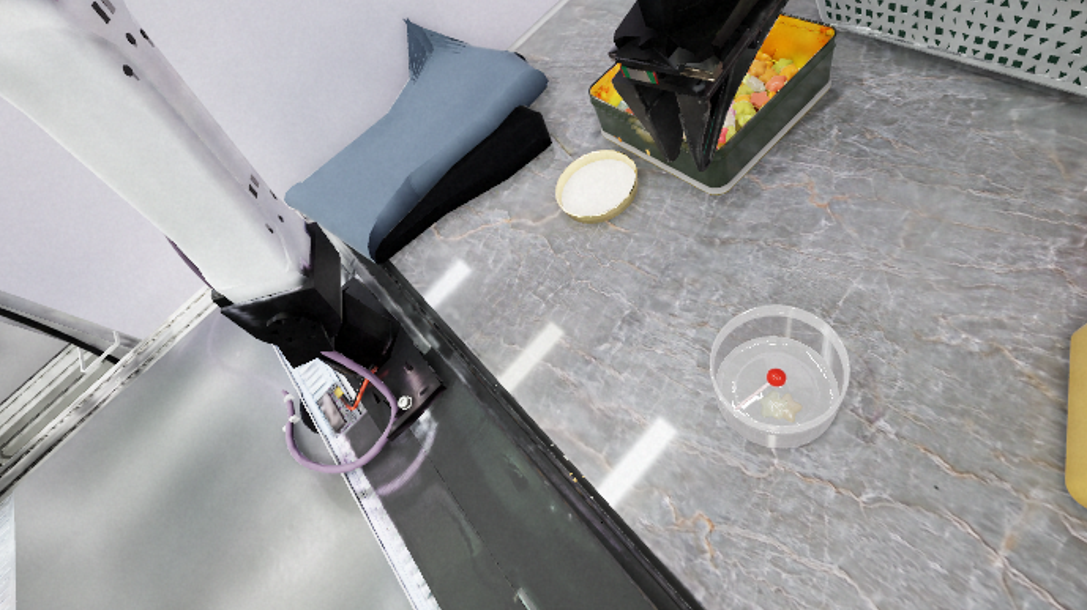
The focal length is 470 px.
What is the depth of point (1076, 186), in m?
0.339
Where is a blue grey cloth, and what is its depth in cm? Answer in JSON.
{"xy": [461, 100], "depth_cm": 57.1}
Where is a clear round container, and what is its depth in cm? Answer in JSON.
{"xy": [731, 369], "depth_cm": 35.4}
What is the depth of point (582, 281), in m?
0.435
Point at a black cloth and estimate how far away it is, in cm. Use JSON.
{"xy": [507, 148], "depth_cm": 53.1}
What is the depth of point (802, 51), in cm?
45.2
